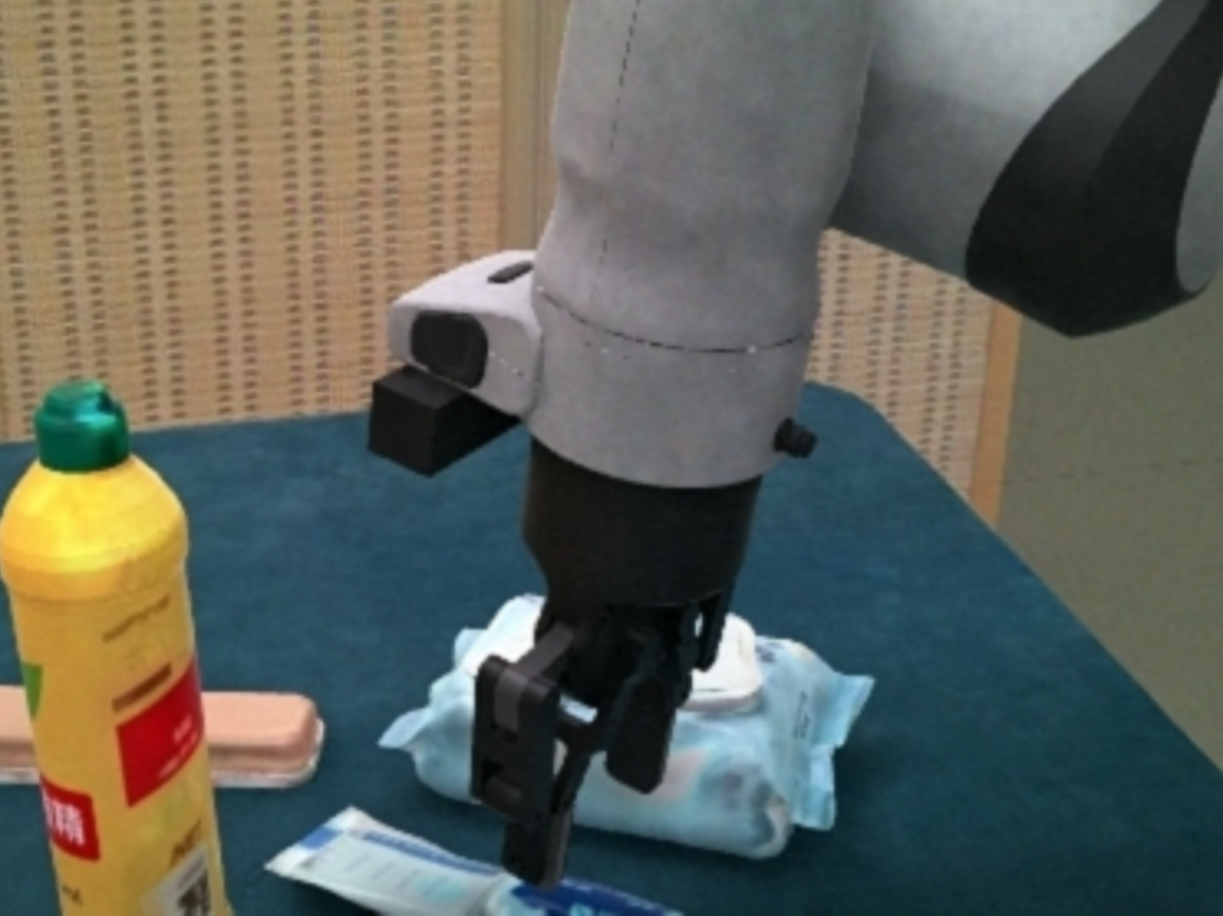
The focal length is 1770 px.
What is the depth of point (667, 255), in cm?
49.4
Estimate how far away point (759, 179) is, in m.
0.48
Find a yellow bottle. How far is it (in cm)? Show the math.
Pixel: (130, 795)
Endpoints: (26, 699), (200, 679)
Size in the image = √((200 − 26)² + (699 − 679)²) = 175 px
Actual size ≈ 5.8 cm
Distance = focal length × actual size ÷ size in the image = 1770 × 5.8 ÷ 175 = 58.7 cm
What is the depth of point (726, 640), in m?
0.75
